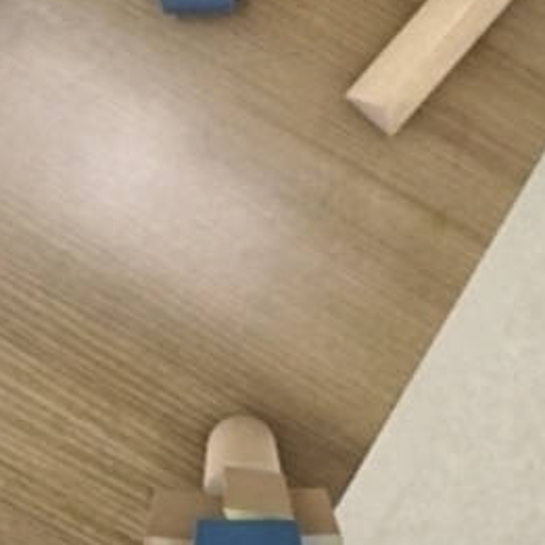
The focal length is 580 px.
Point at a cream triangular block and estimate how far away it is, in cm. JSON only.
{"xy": [404, 86], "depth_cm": 22.4}
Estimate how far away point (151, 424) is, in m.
0.251
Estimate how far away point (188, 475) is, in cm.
25.1
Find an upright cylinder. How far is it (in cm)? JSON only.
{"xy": [237, 439], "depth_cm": 22.4}
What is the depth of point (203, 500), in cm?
19.8
